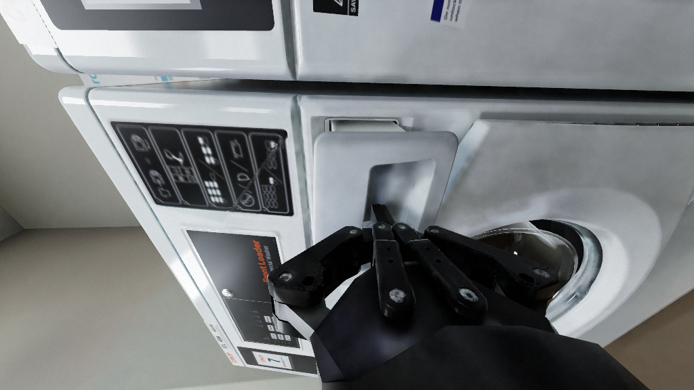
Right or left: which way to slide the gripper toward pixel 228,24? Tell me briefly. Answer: Easy: left.
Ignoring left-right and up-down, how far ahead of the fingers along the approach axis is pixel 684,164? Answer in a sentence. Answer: It's 4.7 centimetres.
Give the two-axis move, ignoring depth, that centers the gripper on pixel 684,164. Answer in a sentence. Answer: Move 34.3 centimetres to the right and 3.1 centimetres up to align with pixel 684,164.
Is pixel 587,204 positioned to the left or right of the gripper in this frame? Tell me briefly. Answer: Going by the photo, right.
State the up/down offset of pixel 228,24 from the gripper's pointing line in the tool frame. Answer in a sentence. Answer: Go 14.6 centimetres up.
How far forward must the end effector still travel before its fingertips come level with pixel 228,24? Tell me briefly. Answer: 4.7 centimetres forward.
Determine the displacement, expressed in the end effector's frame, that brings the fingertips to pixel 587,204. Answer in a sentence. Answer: In gripper coordinates, the offset from the fingertips to pixel 587,204 is 25.8 centimetres to the right, 1.7 centimetres down and 5.1 centimetres forward.
